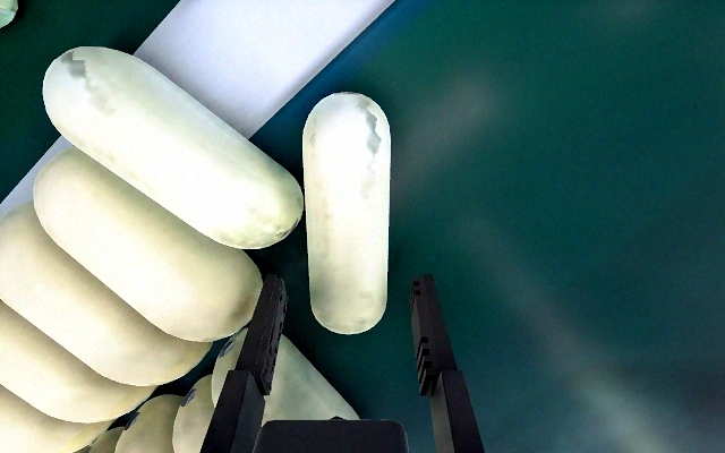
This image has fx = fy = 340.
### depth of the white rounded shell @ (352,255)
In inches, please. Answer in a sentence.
The range from the camera to the white rounded shell @ (352,255) is 4.4 inches.

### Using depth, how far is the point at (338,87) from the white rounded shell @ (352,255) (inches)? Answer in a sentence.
The estimated distance from the white rounded shell @ (352,255) to the point at (338,87) is 2.8 inches.

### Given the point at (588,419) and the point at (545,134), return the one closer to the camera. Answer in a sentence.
Comparing how far the point at (588,419) and the point at (545,134) are from the camera, the nearer is the point at (545,134).

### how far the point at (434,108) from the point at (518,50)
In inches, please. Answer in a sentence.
The Euclidean distance from the point at (434,108) to the point at (518,50) measures 1.5 inches.

